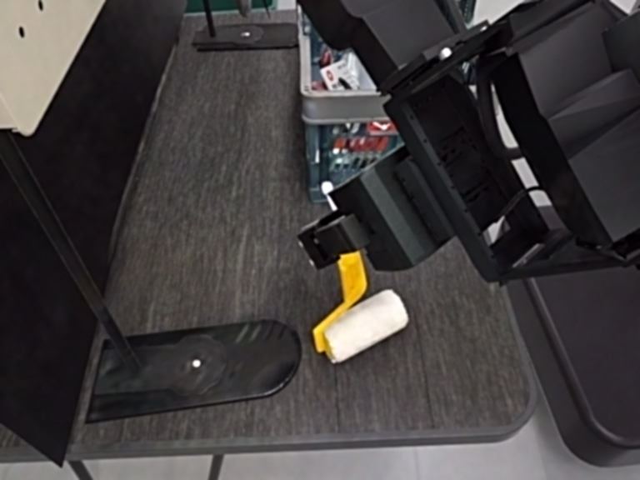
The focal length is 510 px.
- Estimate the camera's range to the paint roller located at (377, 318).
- roughly 18.1 inches
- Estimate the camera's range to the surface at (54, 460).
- roughly 15.8 inches
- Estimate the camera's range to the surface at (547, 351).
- roughly 40.4 inches
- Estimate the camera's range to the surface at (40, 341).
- roughly 15.2 inches
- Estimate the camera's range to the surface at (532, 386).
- roughly 17.7 inches
